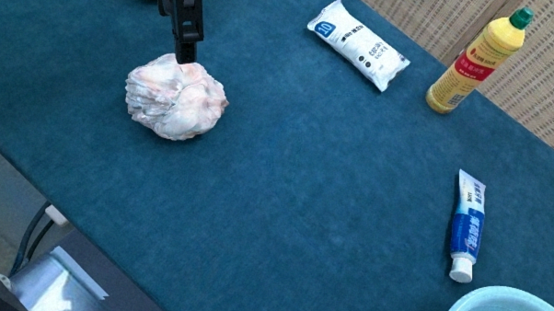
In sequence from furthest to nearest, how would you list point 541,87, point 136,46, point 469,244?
point 541,87 → point 136,46 → point 469,244

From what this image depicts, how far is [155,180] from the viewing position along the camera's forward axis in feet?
1.724

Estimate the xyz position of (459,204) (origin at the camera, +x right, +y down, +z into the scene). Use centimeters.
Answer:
(29.6, 8.0, 62.4)

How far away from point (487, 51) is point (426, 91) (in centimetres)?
16.5

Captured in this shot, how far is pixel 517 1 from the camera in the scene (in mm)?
1085

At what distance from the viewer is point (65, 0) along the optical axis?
631 millimetres

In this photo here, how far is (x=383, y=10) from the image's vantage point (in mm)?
1440

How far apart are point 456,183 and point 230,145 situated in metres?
0.395

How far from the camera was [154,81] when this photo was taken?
51.3cm

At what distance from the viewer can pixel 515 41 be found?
585mm

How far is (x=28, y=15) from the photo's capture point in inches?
23.57

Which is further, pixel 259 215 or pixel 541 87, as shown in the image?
pixel 541 87

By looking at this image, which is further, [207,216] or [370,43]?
[370,43]

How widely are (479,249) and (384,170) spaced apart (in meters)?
0.194

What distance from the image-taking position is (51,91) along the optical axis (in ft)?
1.799

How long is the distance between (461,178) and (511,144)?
19.3 centimetres

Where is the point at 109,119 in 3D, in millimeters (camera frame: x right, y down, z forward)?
(-229, -50, 551)

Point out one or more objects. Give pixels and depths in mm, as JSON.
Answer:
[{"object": "white wipes pack", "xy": [336, 17], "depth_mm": 746}, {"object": "yellow bottle", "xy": [440, 96], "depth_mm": 715}]
